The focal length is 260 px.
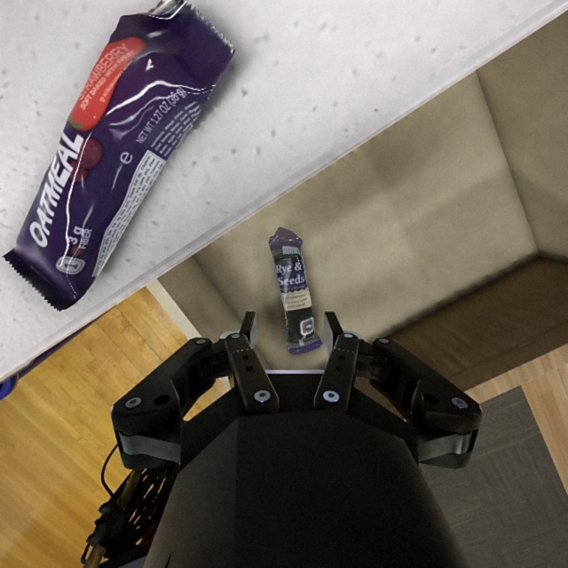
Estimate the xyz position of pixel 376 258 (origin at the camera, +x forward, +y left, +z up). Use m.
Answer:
(0.313, -0.110, 0.030)

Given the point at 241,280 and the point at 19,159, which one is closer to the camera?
the point at 19,159

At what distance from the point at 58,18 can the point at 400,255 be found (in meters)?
0.318

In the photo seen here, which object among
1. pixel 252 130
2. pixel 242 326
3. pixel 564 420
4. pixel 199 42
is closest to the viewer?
pixel 199 42

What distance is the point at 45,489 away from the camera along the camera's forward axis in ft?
4.420

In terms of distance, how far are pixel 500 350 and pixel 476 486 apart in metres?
1.670

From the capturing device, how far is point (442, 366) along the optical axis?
0.254 meters

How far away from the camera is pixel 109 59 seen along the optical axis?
10.2cm

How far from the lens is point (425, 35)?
11.8 cm

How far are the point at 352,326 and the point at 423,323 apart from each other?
0.085 metres

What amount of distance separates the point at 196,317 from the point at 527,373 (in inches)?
11.28

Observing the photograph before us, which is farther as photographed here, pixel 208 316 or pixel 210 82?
pixel 208 316

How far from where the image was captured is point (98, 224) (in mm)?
121

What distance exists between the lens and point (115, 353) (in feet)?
3.703

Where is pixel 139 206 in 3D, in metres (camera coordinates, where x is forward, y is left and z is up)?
(0.139, 0.076, 0.041)

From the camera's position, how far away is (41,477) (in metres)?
1.324

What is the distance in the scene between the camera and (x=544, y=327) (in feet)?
0.759
